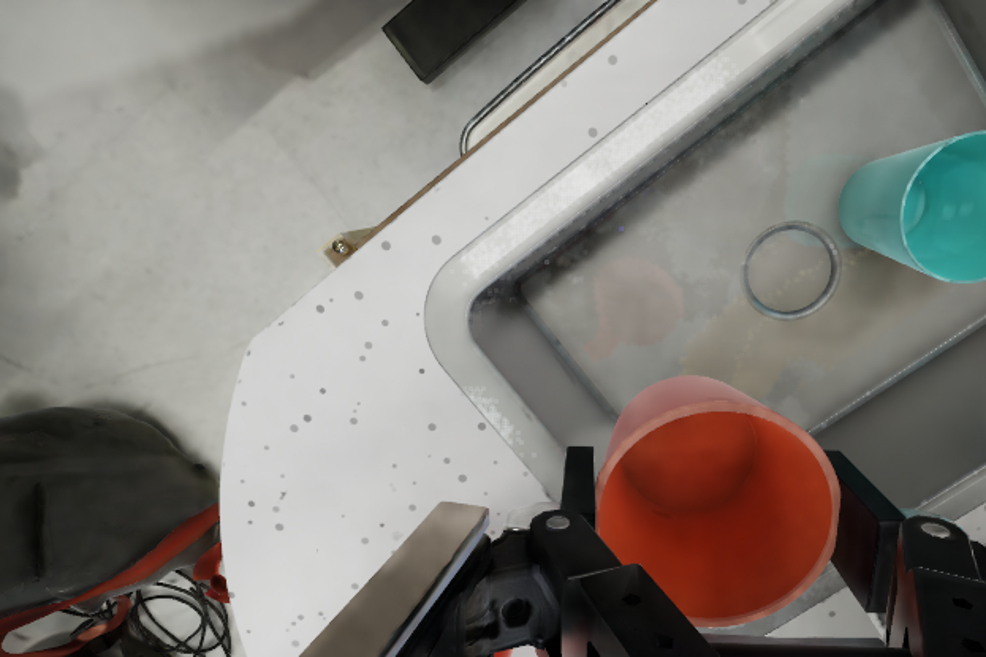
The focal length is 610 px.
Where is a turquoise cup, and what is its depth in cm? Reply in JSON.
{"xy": [923, 216], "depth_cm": 25.7}
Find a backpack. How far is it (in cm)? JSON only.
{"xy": [38, 496], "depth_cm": 61.2}
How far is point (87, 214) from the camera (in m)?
0.76
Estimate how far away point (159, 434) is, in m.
0.77
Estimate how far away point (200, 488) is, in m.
0.77
